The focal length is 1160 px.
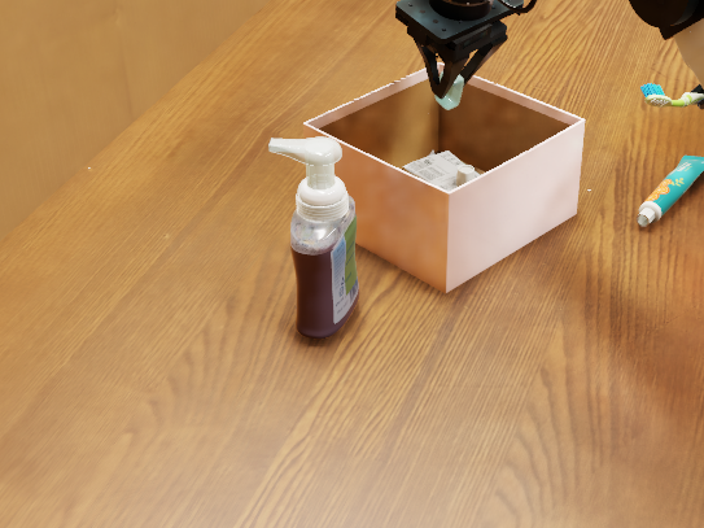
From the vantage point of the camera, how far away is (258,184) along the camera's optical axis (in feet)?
3.91

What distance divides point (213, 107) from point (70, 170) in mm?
200

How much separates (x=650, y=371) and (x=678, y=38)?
0.29 metres

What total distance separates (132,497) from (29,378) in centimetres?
17.3

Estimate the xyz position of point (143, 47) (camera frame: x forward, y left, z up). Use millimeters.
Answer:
(1321, 239, 248)

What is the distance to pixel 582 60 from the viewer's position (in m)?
1.41

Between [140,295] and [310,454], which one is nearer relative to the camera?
[310,454]

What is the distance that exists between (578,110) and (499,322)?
0.41m

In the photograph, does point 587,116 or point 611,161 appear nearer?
point 611,161

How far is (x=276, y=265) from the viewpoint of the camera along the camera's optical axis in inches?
42.09

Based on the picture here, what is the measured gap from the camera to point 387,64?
1423mm

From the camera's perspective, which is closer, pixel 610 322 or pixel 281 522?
pixel 281 522

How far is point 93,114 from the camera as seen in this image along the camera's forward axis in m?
1.25

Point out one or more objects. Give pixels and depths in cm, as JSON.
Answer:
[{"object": "soap pump bottle", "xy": [324, 260], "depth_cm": 92.8}]

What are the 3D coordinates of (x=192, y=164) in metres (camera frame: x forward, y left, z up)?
(1.233, 0.170, 0.106)

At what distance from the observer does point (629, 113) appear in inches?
50.86

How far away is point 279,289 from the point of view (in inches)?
40.81

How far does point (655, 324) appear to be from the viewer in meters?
0.98
